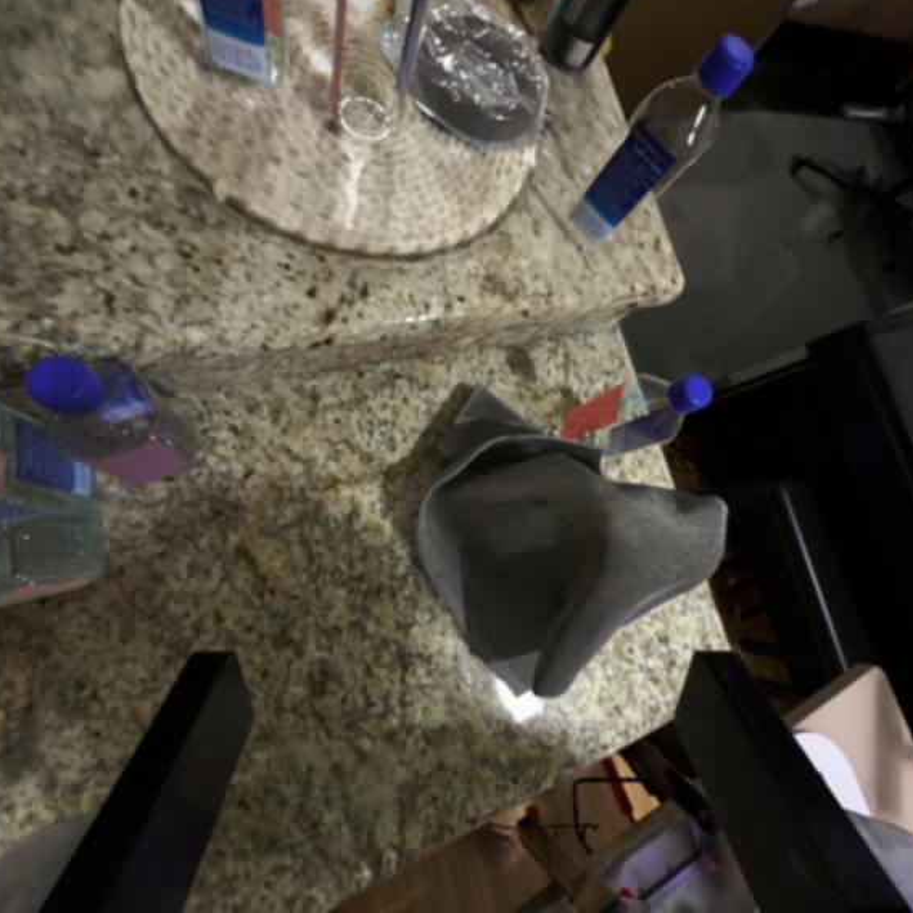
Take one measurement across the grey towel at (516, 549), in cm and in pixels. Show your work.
True size ≈ 23.1 cm
Edge pixels: (420, 504), (648, 612)
Size in the image = √((648 − 420)² + (612 − 504)²) = 252 px
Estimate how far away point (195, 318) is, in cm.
33.7
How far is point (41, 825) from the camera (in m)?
0.338
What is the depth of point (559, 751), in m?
0.465
